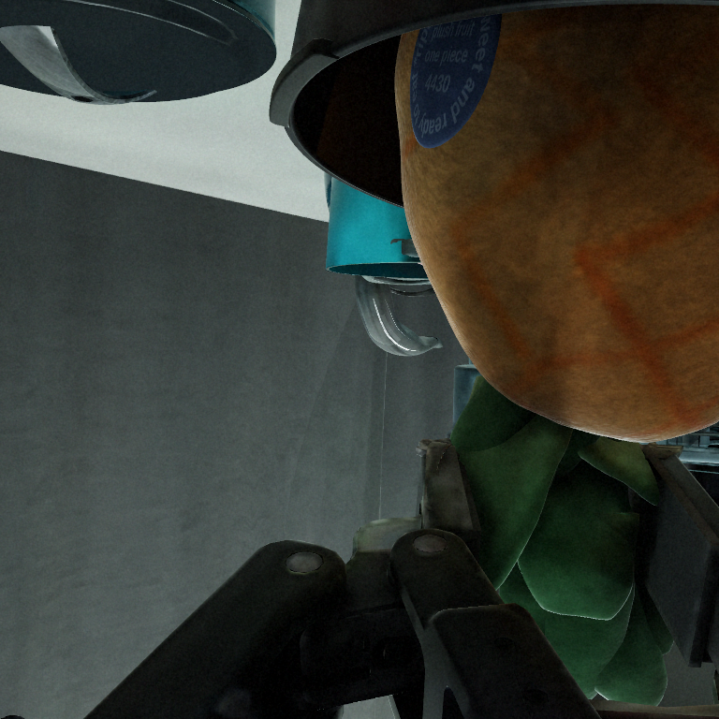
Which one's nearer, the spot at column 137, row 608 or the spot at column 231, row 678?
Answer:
Comparing the spot at column 137, row 608 with the spot at column 231, row 678, the nearer to the camera is the spot at column 231, row 678.
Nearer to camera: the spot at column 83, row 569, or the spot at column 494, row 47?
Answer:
The nearer to the camera, of the spot at column 83, row 569 and the spot at column 494, row 47, is the spot at column 494, row 47.
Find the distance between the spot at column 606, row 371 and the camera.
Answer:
The spot at column 606, row 371 has a depth from the camera of 11.9 cm.
